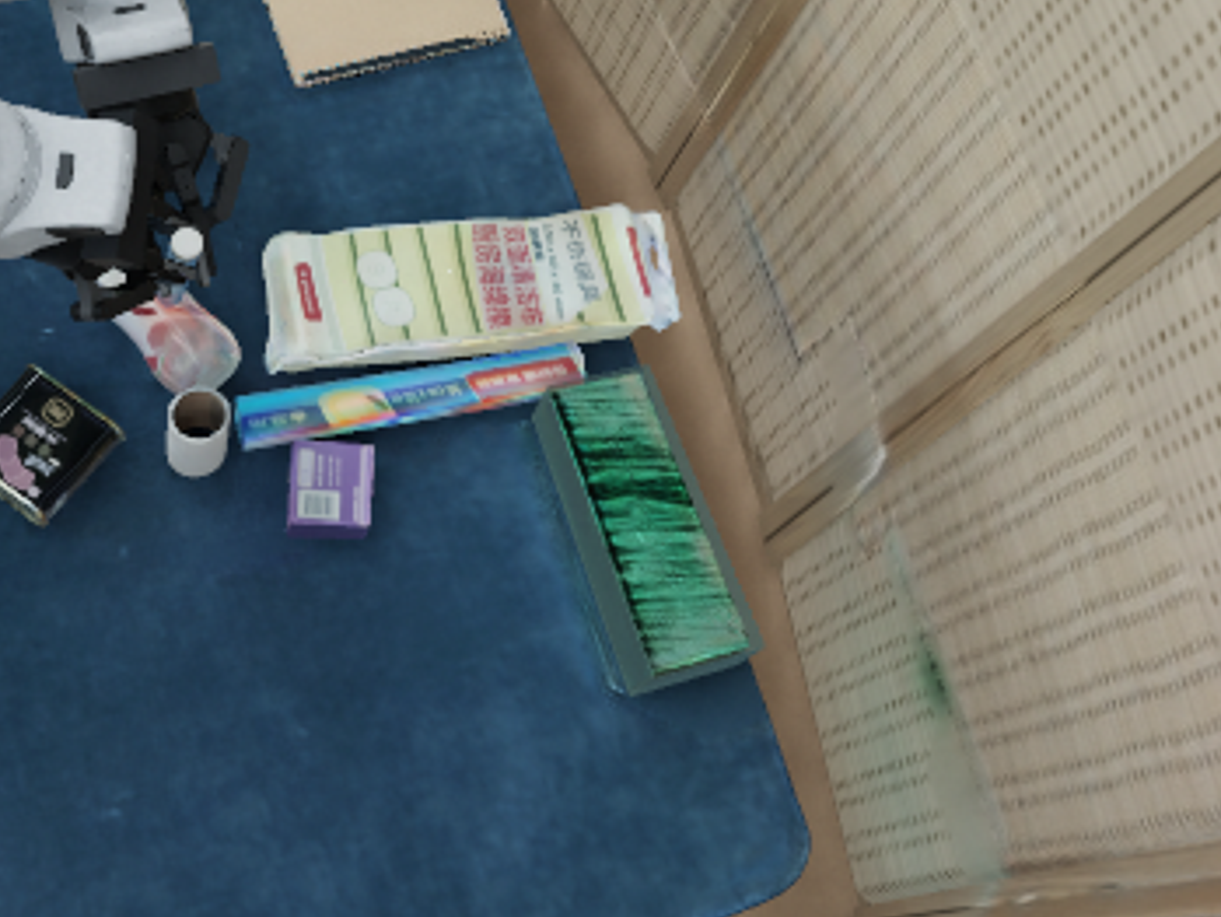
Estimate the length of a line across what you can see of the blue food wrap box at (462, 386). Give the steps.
Actual size ≈ 29.4 cm
Endpoints: (238, 424), (583, 366)
Apparent size = √((583 - 238)² + (424 - 366)²) = 350 px
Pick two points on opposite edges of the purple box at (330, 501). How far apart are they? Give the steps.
Actual size ≈ 7.9 cm
Endpoints: (330, 441), (330, 538)
Apparent size = 538 - 441 = 97 px
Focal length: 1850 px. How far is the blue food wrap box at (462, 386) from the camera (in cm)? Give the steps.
Distance from the camera = focal length · actual size / apparent size = 1850 · 29.4 / 350 = 155.4 cm
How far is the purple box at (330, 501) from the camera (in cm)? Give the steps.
Distance from the camera = focal length · actual size / apparent size = 1850 · 7.9 / 97 = 150.7 cm
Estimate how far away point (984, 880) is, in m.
1.93
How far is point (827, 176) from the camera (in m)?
2.07
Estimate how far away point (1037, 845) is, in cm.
180.1
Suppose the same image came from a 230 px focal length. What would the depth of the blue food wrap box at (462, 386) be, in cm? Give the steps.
Distance from the camera = focal length · actual size / apparent size = 230 · 29.4 / 350 = 19.3 cm
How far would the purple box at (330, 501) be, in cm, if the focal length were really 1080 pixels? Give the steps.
Distance from the camera = focal length · actual size / apparent size = 1080 · 7.9 / 97 = 88.0 cm
